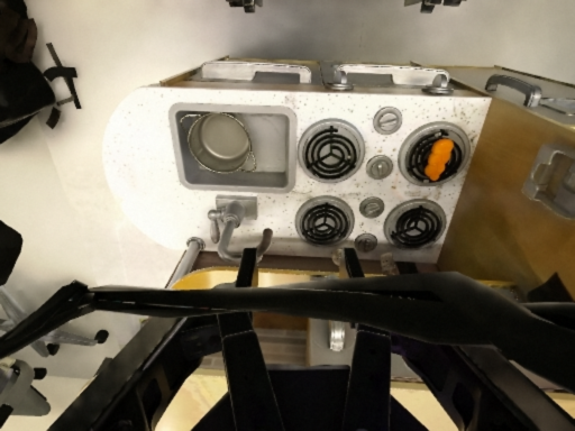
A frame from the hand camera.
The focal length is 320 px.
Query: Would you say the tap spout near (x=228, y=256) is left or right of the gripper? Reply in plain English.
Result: Left, that's it.
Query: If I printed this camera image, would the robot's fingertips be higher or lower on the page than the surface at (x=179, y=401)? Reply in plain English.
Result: The robot's fingertips are higher in the camera image.
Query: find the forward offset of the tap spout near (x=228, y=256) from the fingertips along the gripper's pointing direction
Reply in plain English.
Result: 32.2 centimetres or so.
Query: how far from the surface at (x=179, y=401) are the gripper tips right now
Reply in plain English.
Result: 32.6 centimetres, roughly.
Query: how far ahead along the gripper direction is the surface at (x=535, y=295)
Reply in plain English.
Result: Close to 19.3 centimetres.
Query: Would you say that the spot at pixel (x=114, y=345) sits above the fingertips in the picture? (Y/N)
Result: N.
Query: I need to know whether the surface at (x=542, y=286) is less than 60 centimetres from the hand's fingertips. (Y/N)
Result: Y.
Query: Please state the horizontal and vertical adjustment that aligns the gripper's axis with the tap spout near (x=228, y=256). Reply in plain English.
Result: Go 11.0 centimetres left and 22.7 centimetres down.
